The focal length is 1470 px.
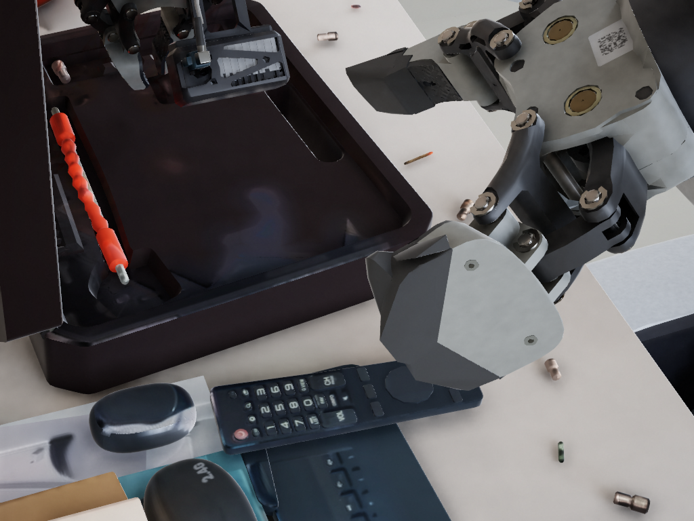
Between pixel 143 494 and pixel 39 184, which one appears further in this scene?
pixel 143 494

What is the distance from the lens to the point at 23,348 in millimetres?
914

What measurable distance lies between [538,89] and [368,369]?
442mm

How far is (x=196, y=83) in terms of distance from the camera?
862 mm

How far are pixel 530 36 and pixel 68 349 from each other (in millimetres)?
453

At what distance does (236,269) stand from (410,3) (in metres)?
1.721

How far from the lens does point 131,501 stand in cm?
74.7

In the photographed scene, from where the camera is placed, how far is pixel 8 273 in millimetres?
798

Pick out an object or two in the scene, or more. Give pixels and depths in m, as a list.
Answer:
- black remote control (251,429): 0.854 m
- small metal cylinder (619,500): 0.856 m

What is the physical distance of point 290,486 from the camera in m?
0.842

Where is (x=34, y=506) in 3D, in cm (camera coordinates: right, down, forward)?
(-16.3, 12.9, 76.8)

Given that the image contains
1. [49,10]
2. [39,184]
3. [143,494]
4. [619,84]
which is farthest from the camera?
[49,10]

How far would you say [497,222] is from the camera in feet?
1.459

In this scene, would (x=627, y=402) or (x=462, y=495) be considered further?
(x=627, y=402)

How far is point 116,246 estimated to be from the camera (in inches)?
36.68

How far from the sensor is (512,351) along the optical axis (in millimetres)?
464

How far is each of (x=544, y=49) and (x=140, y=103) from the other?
597 mm

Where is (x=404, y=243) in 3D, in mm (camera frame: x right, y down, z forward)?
(37, -11, 948)
